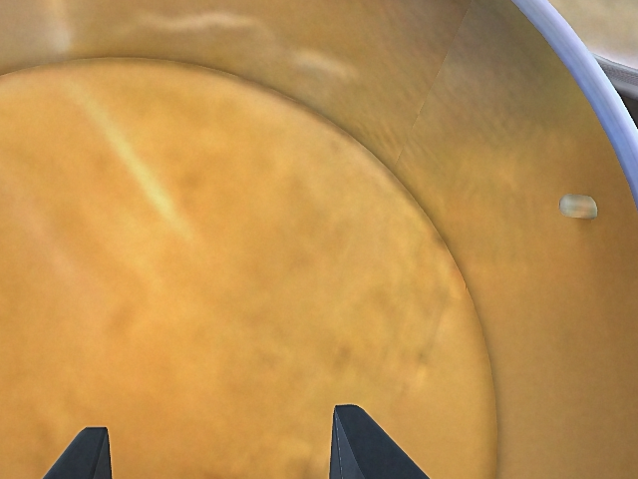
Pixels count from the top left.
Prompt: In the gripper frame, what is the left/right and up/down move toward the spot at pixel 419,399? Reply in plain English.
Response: Aligning the claw with the spot at pixel 419,399 in the end effector's frame takes 5.3 centimeters to the right and 7.7 centimeters down.

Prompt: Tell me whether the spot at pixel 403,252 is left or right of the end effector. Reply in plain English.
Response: The spot at pixel 403,252 lies to the gripper's right.

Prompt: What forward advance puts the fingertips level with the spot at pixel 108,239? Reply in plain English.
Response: Looking down the gripper's axis, the fingertips are behind the spot at pixel 108,239 by 13.1 centimeters.

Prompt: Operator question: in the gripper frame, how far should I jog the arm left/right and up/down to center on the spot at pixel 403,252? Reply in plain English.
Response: To line the gripper up with the spot at pixel 403,252 in its own frame, it should move 5.3 centimeters to the right and 5.2 centimeters down.

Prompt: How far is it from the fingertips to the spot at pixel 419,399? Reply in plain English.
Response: Distance from the claw tips to the spot at pixel 419,399 is estimated at 13.6 centimeters.

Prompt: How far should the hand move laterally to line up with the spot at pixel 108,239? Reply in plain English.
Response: I need to move sideways to line up with the spot at pixel 108,239, and the move is 2.8 centimeters to the left.

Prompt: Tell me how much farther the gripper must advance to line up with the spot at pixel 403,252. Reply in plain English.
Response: Depth-wise, along the approach, the spot at pixel 403,252 lies in front of the fingers by 13.1 centimeters.

